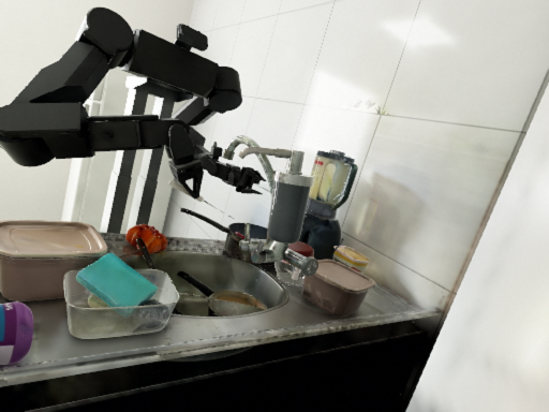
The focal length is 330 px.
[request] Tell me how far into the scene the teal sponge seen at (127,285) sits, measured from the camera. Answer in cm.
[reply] It's about 56.2 cm away.
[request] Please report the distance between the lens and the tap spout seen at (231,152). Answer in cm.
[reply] The camera is 69.9 cm from the tap spout seen at (231,152).
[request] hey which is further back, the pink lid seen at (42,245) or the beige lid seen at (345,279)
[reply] Looks like the beige lid.
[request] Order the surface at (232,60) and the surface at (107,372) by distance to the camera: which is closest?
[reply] Going with the surface at (107,372).
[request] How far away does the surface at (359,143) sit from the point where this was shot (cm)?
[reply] That's 126.7 cm.
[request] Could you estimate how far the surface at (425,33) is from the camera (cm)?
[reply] It's roughly 110.0 cm from the lens.
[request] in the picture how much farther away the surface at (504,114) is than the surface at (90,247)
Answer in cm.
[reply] Around 27.2 cm deeper.
